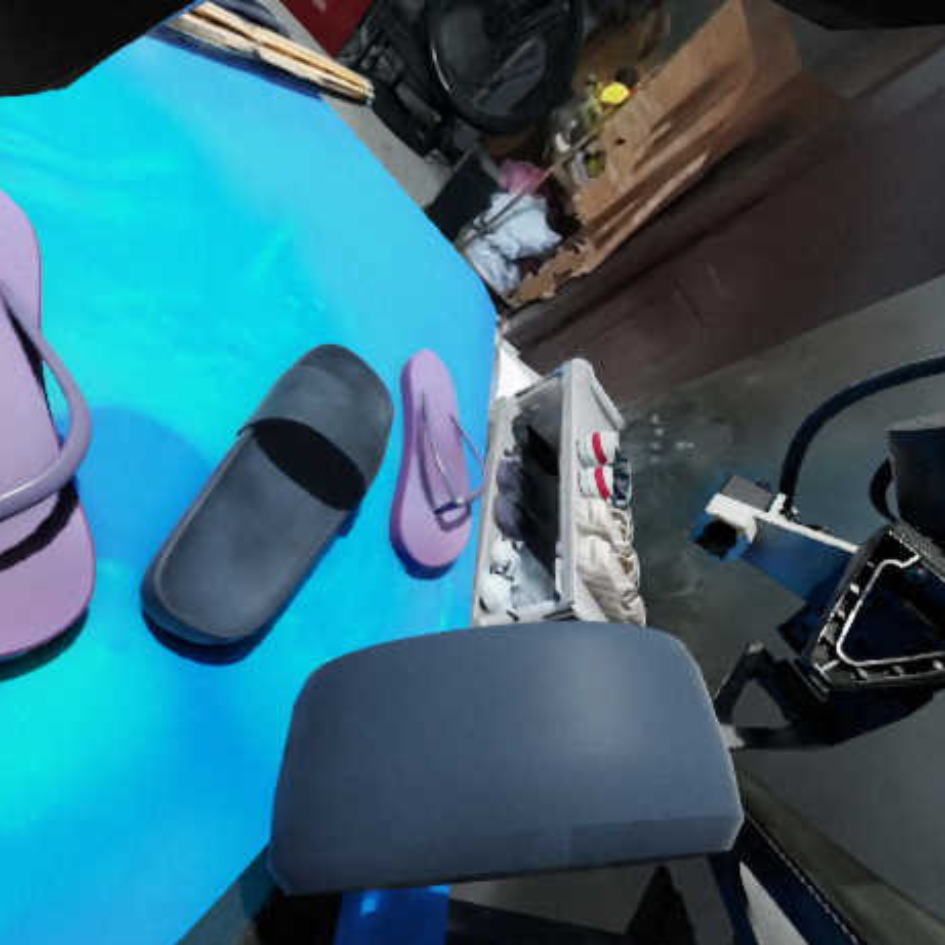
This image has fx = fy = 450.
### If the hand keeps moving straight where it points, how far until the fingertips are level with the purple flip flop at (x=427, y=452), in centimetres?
About 37.6 cm.

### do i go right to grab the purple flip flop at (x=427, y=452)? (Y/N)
N

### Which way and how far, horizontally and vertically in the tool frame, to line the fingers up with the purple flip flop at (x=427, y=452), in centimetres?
Left by 6.9 cm; down by 2.5 cm.

